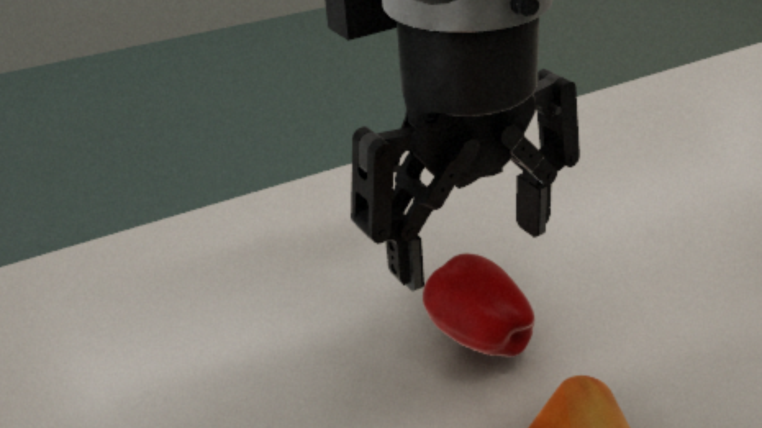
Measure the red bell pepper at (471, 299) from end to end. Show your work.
Physical size ~ 7.3 cm
Edge pixels: (439, 267), (522, 350)
Size in the image = sqrt((522 - 439)**2 + (350 - 267)**2) = 117 px
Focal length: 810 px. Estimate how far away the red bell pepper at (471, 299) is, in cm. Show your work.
Depth = focal length * physical size / size in the image = 810 * 7.3 / 117 = 50.5 cm
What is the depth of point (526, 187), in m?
0.508
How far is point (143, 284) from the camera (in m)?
0.602
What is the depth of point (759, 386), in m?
0.502
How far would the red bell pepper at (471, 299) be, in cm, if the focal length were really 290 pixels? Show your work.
Depth = focal length * physical size / size in the image = 290 * 7.3 / 117 = 18.1 cm
